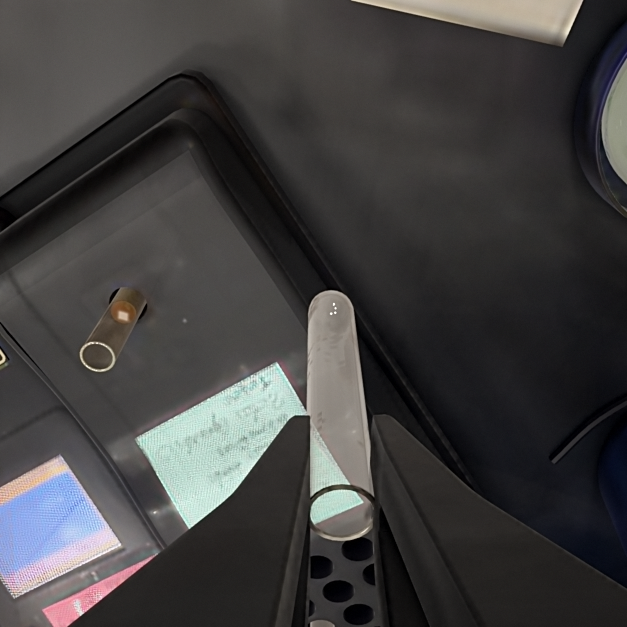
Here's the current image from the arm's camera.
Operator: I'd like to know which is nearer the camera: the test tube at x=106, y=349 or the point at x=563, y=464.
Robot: The test tube at x=106, y=349.
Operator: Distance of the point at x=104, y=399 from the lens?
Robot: 26.3cm.
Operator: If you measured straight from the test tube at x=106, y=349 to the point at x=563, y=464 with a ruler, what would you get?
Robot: 28.2cm.
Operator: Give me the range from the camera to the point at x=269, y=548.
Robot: 5.6cm.
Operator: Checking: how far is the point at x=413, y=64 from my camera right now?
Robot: 27.7cm.
